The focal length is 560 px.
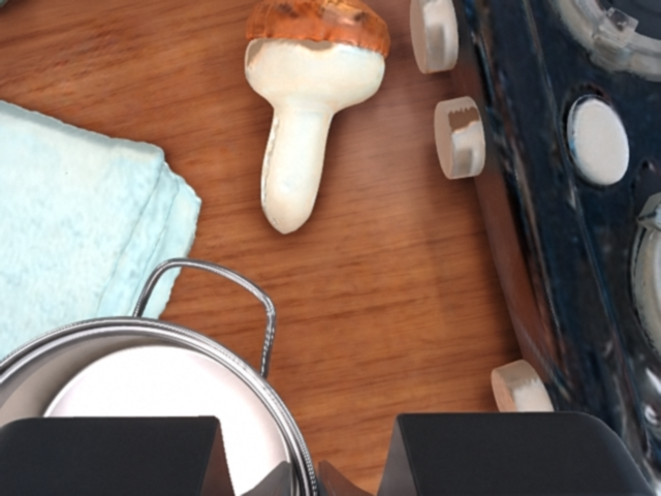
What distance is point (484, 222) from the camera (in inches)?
8.90

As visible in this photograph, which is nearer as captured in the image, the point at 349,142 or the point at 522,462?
the point at 522,462

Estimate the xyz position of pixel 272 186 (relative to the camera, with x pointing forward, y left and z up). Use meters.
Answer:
(0.212, 0.022, 0.023)

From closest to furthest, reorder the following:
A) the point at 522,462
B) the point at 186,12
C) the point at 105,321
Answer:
the point at 522,462
the point at 105,321
the point at 186,12

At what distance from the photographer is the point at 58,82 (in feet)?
0.794

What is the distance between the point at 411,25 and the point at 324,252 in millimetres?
96

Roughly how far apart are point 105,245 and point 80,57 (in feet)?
0.279

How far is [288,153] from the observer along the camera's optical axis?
21.0 cm

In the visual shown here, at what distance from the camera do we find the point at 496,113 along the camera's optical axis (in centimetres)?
19.1

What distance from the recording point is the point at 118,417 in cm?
4.9

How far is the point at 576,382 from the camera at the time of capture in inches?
7.03

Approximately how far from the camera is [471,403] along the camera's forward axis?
0.219m

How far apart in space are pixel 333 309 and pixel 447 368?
50 millimetres

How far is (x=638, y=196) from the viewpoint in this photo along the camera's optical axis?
18.6 cm

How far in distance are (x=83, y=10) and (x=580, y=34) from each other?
202 millimetres

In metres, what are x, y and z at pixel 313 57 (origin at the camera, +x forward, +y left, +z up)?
(0.194, 0.006, 0.065)

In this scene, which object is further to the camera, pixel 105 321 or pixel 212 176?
pixel 212 176
